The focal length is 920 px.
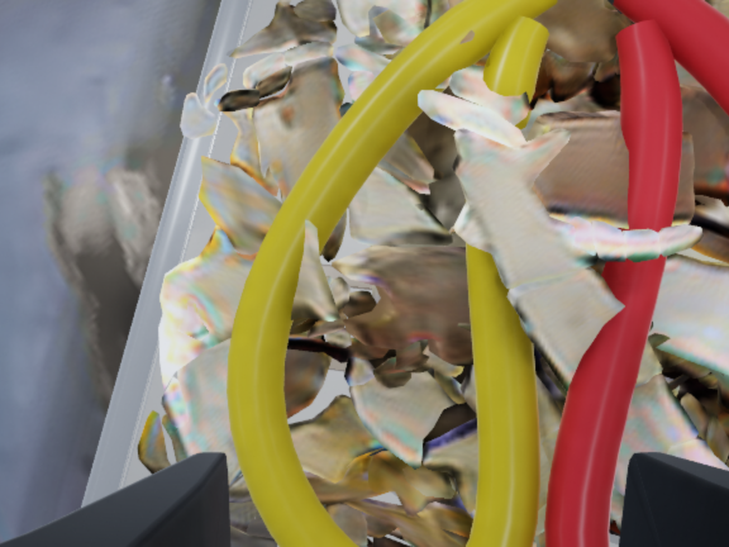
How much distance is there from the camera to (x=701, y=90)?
16.1 cm

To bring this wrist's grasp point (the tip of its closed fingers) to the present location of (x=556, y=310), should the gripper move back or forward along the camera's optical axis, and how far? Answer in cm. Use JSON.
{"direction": "forward", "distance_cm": 5.8}

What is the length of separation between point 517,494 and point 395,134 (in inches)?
2.47

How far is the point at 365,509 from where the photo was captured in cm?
18.7

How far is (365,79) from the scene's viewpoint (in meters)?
0.19

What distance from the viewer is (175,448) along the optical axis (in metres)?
0.20

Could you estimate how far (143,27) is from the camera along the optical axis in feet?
0.90

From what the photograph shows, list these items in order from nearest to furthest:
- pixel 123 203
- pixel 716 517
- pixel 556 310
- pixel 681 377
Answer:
pixel 716 517
pixel 556 310
pixel 681 377
pixel 123 203

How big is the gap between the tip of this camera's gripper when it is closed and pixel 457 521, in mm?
83

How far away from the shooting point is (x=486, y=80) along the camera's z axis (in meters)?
0.16

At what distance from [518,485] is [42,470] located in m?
0.14

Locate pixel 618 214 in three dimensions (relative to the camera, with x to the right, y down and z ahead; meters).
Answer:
(0.040, -0.009, 0.149)

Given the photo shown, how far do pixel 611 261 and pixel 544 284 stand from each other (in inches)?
0.43

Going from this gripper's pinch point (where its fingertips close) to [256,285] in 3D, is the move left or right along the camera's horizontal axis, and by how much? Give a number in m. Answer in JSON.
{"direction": "left", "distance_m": 0.024}

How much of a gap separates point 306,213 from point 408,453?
0.05 m

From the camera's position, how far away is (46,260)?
10.06 inches

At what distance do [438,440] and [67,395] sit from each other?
114 millimetres

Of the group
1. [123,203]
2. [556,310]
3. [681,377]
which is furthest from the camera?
[123,203]

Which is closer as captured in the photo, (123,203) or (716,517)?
(716,517)

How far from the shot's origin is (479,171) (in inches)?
5.41

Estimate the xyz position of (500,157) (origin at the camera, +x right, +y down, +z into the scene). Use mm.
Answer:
(20, -17, 137)

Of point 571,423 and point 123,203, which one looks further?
point 123,203

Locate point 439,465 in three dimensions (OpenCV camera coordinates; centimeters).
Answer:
(1.4, 3.5, 16.9)

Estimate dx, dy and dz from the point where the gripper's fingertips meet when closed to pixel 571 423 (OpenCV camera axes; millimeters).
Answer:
(27, 1, 61)

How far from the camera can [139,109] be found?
265mm

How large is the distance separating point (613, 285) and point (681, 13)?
4.6cm

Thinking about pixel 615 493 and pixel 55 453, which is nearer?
pixel 615 493
